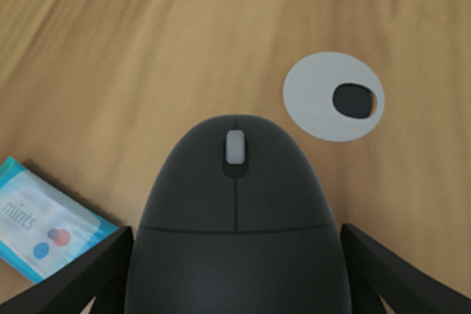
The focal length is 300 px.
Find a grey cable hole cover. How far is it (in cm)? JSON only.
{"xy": [299, 91], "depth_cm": 20.5}
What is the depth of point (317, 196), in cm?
9.6
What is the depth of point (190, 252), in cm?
7.8
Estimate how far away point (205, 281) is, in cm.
7.4
